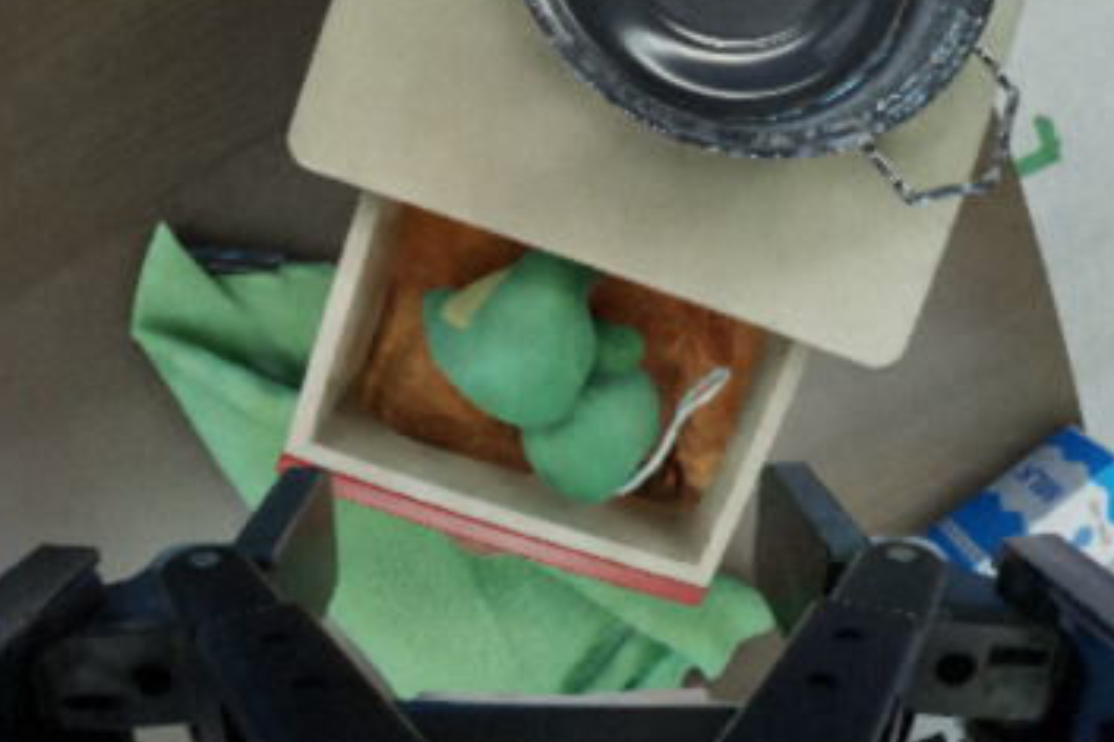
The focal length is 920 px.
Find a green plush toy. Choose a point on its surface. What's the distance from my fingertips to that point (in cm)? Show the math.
Where the fingertips would meet: pixel (545, 505), depth: about 16.1 cm
Green plush toy: pixel (604, 434), depth: about 21.7 cm
Forward = object depth - fingertip depth = 21.7 - 16.1 = 5.6 cm
Right of the fingertips: about 1.5 cm
Down from the fingertips: about -0.5 cm
Total distance = sqrt(forward^2 + right^2 + down^2) = sqrt(5.6^2 + 1.5^2 + (-0.5)^2) = 5.8 cm
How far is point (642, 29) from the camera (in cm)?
18.7
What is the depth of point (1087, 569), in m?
0.093
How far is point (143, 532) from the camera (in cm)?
32.8
